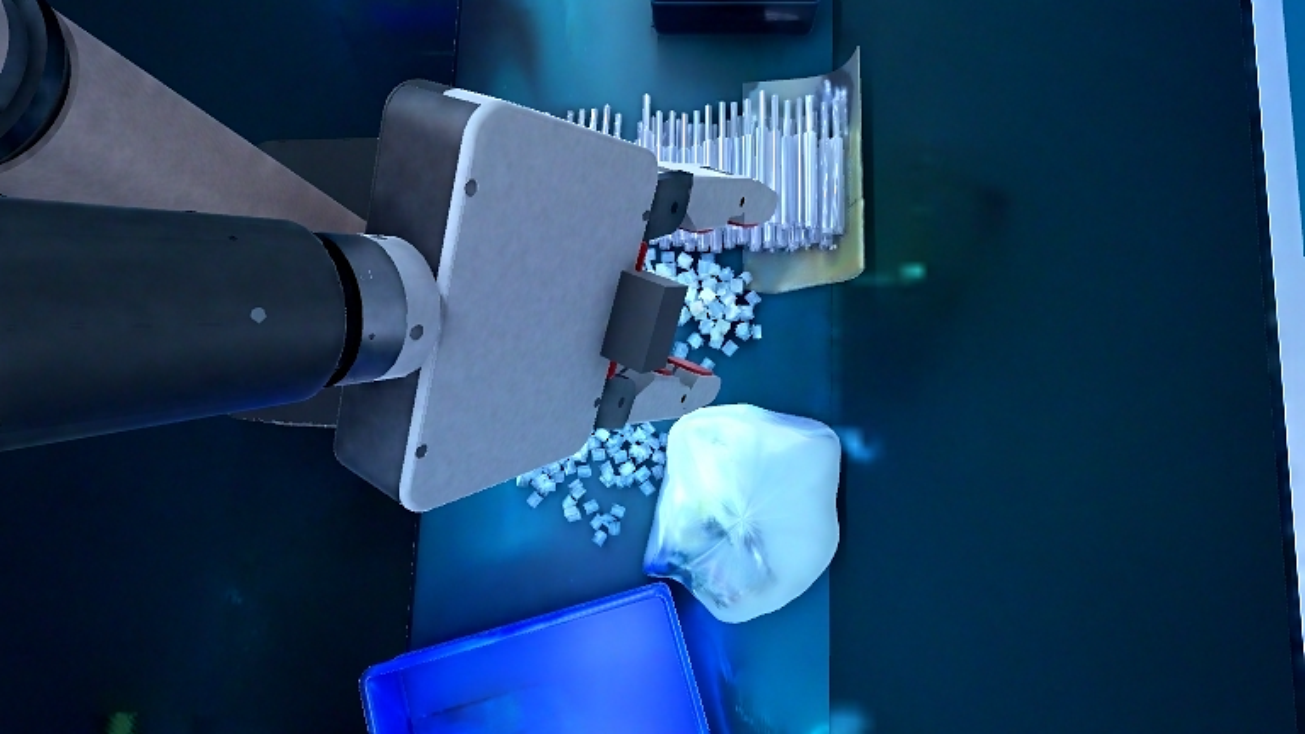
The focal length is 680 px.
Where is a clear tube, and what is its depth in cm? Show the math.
Pixel: (826, 167)
Edge pixels: (825, 101), (825, 236)
Apparent size = 236 − 101 = 135 px
Actual size ≈ 13.5 cm
Depth = focal length × actual size ÷ apparent size = 680 × 13.5 ÷ 135 = 68.0 cm
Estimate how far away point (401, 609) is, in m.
1.302
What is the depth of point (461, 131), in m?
0.200
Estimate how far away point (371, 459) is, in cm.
23.8
